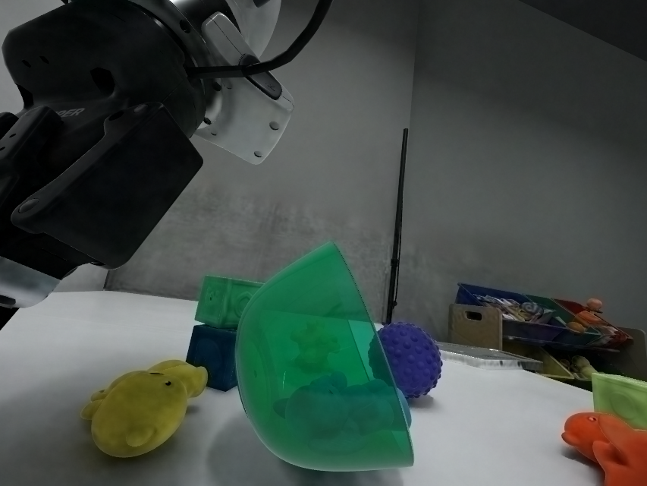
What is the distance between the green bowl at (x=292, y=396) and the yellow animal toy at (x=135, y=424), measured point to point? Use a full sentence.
The vector from the green bowl at (x=292, y=396) to the yellow animal toy at (x=135, y=424) has a length of 93 mm.
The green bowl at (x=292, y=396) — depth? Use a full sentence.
From the viewpoint of this photo, the green bowl at (x=292, y=396) is 121 mm away.
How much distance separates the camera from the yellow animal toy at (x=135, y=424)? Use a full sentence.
From the lens, the yellow animal toy at (x=135, y=424) is about 137 mm away.
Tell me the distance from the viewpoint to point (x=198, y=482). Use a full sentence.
Point (x=198, y=482) is at a depth of 134 mm.
